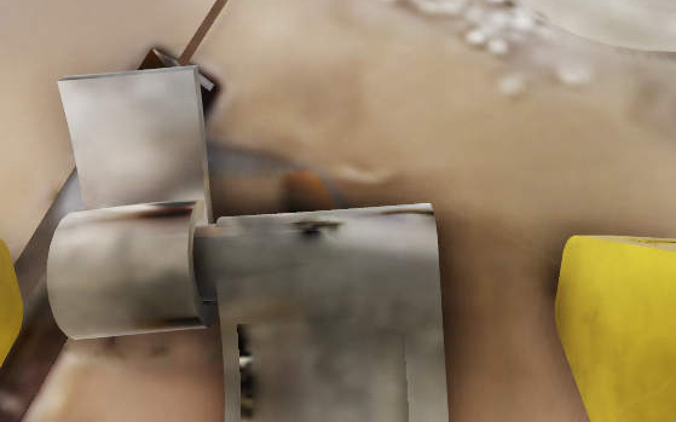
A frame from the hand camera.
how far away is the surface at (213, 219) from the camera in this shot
Approximately 8.7 centimetres
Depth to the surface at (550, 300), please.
Approximately 8.6 centimetres
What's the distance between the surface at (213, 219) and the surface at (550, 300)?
Approximately 5.3 centimetres
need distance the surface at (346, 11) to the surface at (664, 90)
Approximately 5.4 centimetres
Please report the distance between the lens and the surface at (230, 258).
Approximately 7.6 centimetres
